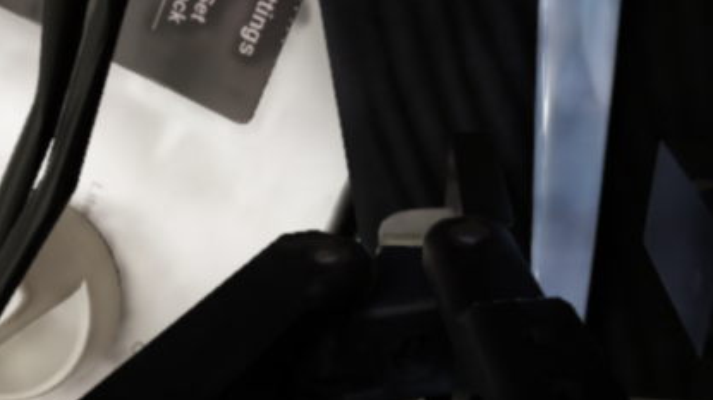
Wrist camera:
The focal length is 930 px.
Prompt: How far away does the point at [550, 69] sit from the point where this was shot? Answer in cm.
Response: ~17.6cm

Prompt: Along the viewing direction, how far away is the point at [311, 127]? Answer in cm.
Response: ~21.6cm

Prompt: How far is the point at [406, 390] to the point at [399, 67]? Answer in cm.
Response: ~8.2cm

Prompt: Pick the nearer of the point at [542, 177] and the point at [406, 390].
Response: The point at [406, 390]

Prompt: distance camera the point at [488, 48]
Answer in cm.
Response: ~18.2cm

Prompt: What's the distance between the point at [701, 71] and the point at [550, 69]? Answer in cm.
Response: ~3.3cm

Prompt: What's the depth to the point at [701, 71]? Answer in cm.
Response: ~18.4cm

